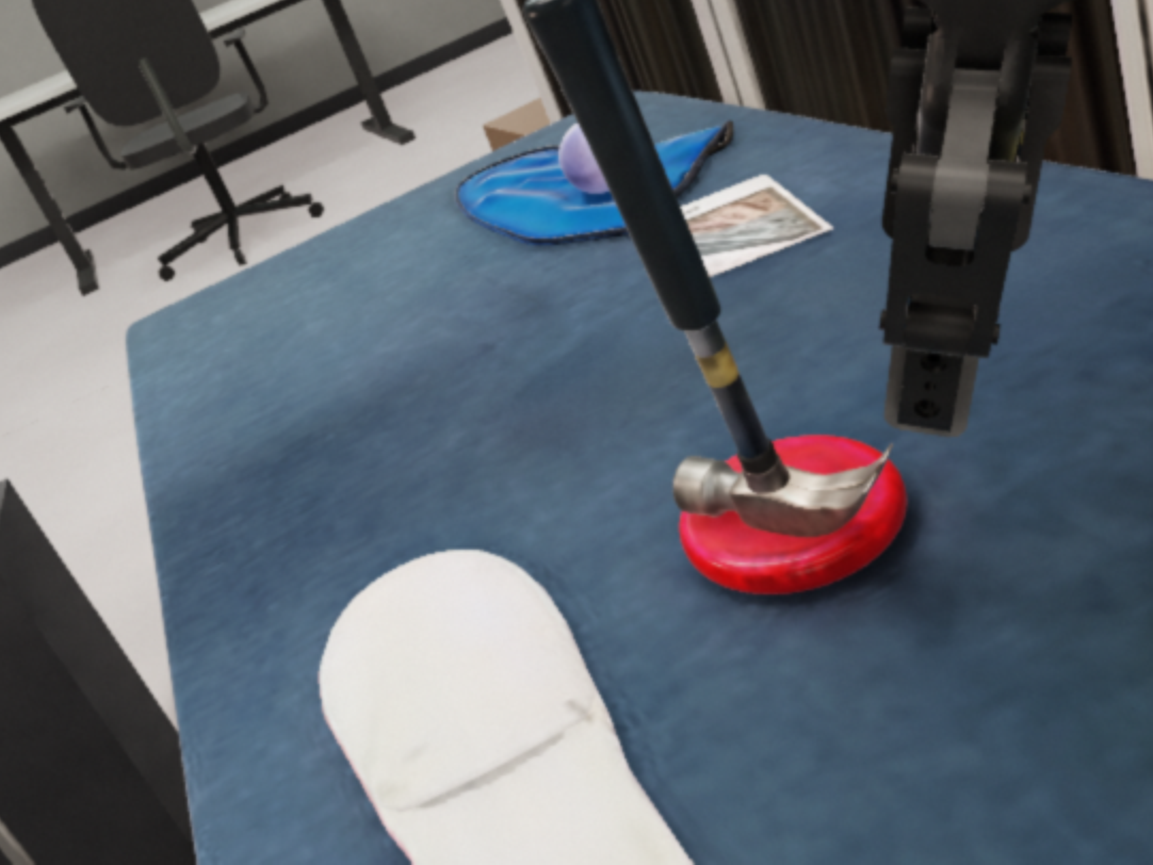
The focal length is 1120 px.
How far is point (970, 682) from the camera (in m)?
0.380
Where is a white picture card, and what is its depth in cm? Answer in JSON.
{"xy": [783, 220], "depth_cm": 76.5}
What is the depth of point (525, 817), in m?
0.387
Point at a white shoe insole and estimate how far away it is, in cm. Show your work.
Location: (465, 780)
Opposite edges: (373, 807), (596, 688)
Span in the image = √((596 - 373)² + (807 - 688)²) = 253 px
Real span ≈ 9.4 cm
Depth = focal length · real span / span in the image = 1120 · 9.4 / 253 = 41.6 cm
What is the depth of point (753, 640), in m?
0.433
